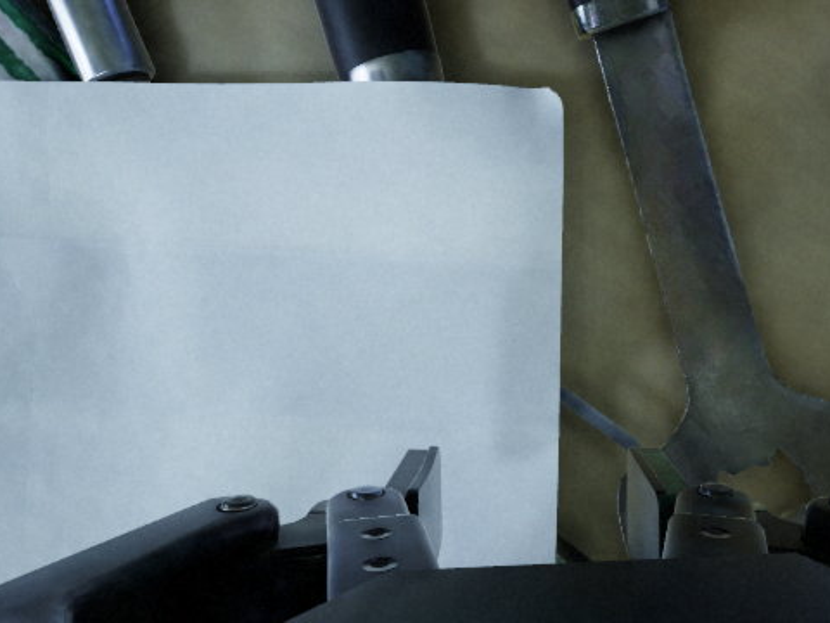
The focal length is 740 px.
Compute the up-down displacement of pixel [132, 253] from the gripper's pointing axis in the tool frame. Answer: 5.3 cm up
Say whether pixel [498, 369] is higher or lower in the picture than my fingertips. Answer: higher
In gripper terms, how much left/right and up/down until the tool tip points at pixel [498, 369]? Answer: 0.8 cm to the left, then 2.3 cm up
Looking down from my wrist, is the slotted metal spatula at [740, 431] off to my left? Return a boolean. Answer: false
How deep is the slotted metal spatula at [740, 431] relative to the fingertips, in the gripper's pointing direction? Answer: 6.3 cm
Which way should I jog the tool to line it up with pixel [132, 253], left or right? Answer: left
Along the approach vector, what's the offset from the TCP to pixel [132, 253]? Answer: 4.2 cm
